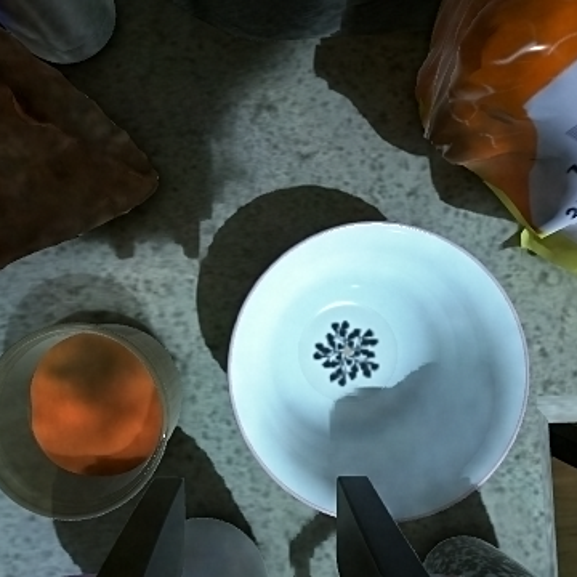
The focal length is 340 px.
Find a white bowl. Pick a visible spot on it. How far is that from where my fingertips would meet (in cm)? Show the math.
Where the fingertips would meet: at (260, 516), depth ≈ 8.2 cm
White bowl: at (356, 353), depth ≈ 22.4 cm
Forward = object depth - fingertip depth = 22.4 - 8.2 = 14.2 cm
Right of the fingertips ≈ 6.5 cm
Down from the fingertips ≈ -1.2 cm
Straight-line distance = √(forward² + right² + down²) = √(14.2² + 6.5² + (-1.2)²) = 15.7 cm
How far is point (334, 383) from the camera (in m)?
0.224
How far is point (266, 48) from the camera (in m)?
0.238
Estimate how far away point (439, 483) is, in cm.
17.0
